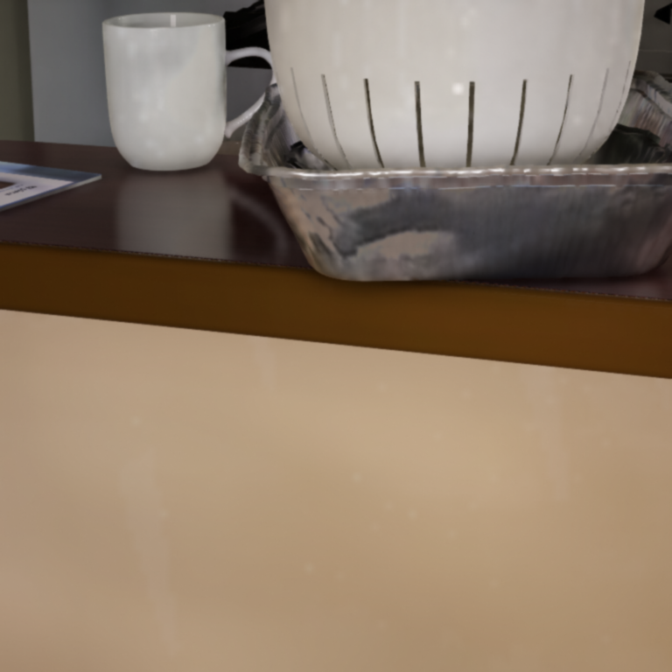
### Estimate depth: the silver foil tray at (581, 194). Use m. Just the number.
0.854

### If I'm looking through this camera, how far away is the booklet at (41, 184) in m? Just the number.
1.108

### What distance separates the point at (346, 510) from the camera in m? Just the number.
1.028

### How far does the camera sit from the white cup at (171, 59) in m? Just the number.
1.115

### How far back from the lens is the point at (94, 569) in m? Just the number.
1.109

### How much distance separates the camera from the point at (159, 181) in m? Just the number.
1.125

